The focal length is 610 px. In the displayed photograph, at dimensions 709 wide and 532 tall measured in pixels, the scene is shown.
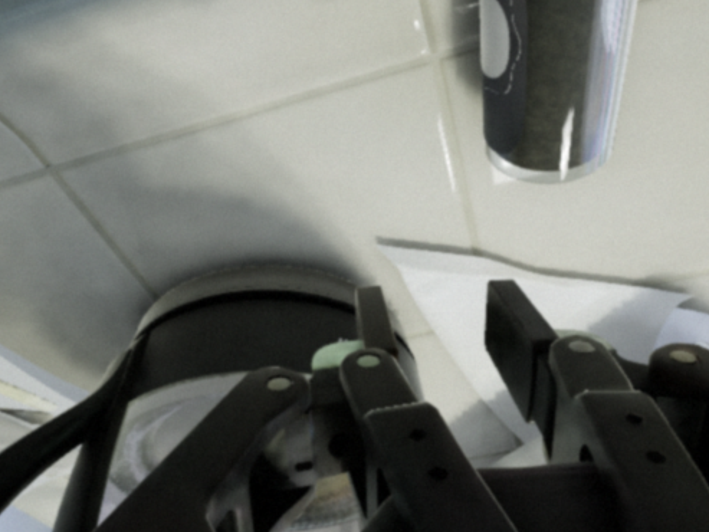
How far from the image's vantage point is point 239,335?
0.246 metres

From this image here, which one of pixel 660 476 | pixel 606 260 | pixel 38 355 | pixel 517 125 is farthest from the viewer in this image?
pixel 38 355

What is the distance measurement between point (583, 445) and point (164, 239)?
208 mm

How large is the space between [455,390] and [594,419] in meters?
0.275

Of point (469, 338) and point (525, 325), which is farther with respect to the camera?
point (469, 338)

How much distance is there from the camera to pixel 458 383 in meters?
0.361

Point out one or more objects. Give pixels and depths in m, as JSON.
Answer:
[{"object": "small cylindrical container", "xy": [554, 10], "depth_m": 0.157}]

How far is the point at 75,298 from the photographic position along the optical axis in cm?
29.1

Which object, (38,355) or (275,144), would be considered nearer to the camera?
(275,144)

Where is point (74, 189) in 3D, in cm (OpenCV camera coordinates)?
(-11.3, -3.1, 24.4)

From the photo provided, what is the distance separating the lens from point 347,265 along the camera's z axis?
28.4 centimetres

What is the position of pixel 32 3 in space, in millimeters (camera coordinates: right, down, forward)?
(-105, -86, 195)

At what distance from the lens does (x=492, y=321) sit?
164 mm

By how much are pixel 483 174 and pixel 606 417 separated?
165mm

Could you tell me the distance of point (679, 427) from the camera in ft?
0.398

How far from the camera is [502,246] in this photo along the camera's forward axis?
0.919ft

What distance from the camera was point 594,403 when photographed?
101 millimetres

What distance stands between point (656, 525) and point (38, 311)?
0.958 feet
